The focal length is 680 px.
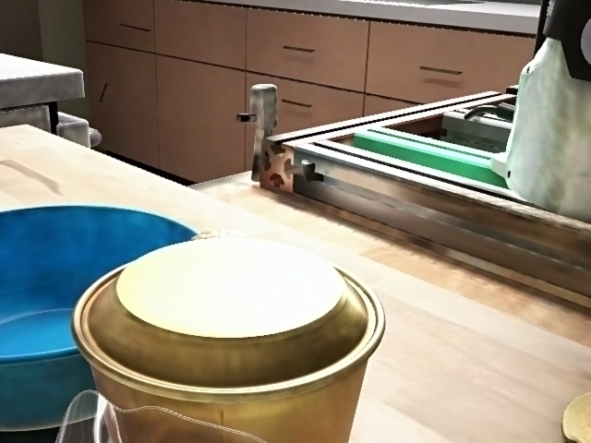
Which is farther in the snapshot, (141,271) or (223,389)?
(141,271)

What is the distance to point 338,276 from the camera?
0.165 metres

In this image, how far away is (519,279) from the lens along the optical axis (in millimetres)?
438

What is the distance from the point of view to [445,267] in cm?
45.8

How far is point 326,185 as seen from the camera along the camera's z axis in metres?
0.542

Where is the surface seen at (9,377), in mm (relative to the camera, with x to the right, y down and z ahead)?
(-75, 41, 179)

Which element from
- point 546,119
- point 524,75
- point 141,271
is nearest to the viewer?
point 141,271

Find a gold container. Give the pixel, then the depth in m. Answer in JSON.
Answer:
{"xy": [253, 326], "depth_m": 0.140}

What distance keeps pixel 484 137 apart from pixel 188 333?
1.935 feet

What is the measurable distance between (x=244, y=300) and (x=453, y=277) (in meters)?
0.316

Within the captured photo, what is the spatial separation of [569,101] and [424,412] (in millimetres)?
266

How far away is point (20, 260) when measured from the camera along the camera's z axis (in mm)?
273

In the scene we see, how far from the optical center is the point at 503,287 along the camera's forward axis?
0.433 metres

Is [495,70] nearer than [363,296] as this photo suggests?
No

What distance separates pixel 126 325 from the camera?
0.468ft

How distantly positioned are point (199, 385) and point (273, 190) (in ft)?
1.504

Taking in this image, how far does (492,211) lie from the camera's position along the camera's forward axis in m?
0.439

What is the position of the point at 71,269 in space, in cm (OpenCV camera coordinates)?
(-9.3, 2.0, 28.0)
